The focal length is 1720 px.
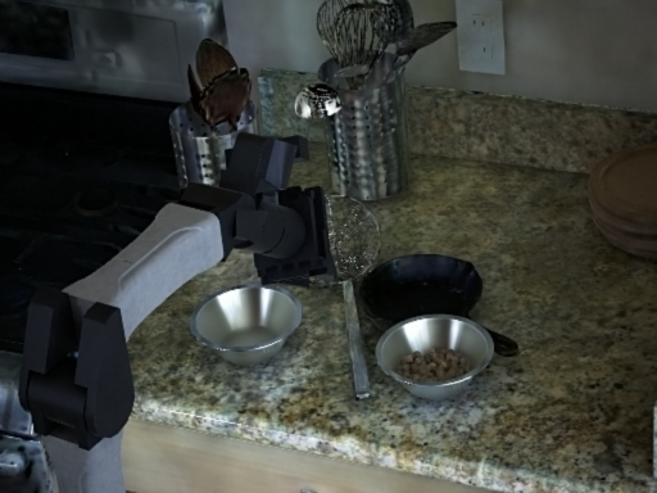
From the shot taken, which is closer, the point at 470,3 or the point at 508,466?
the point at 508,466

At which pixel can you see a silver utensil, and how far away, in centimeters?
(354,326), 215.1 centimeters

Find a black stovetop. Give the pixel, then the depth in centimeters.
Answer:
[21, 136], 264.0 centimeters

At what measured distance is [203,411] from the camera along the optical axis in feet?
6.786

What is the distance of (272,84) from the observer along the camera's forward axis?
2.555 m

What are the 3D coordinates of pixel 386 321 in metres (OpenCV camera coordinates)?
(0.072, 0.093, 2.128)

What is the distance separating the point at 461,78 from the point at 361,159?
200 mm

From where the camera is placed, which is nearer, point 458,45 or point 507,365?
point 507,365

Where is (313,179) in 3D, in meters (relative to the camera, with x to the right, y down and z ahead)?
(-0.021, -0.098, 2.494)

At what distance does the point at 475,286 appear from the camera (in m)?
2.190

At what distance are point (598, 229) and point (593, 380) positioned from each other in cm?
33.0

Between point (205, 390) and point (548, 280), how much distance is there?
47.1 centimetres

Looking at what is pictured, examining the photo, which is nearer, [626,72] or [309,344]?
[309,344]

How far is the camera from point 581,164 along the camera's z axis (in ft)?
7.973

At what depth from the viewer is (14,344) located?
2.183 m

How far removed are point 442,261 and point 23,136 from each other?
757mm

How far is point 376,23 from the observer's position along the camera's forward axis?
2.363m

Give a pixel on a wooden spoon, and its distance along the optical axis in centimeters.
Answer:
(234, 95), 225.7 centimeters

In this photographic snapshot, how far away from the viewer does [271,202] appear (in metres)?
1.875

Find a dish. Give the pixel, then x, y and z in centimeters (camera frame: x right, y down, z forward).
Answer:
(220,320), at (-13.7, 9.3, 218.2)

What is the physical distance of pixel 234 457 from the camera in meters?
2.103
